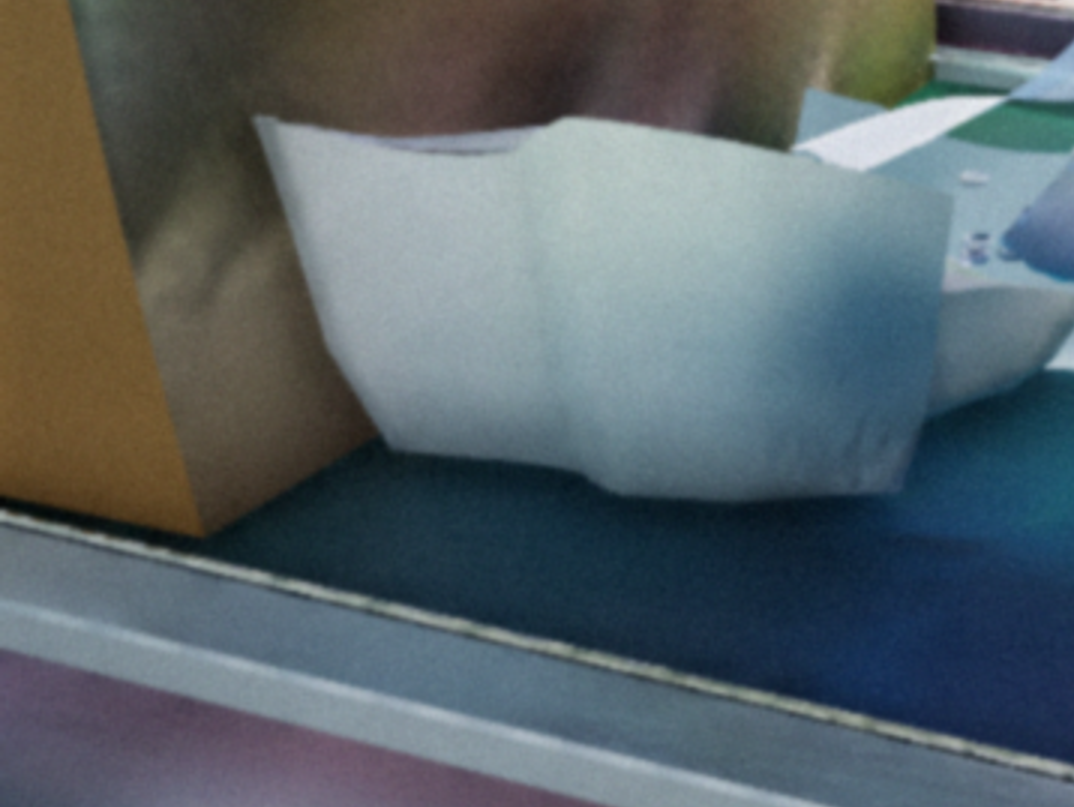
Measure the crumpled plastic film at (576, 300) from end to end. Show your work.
Real size ≈ 17.2 cm
Opposite edges: (297, 254), (1028, 376)
Apparent size = sqrt((1028 - 297)^2 + (376 - 254)^2) = 741 px
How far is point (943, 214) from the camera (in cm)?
73.5
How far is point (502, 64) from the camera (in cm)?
85.6
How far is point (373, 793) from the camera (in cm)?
65.3
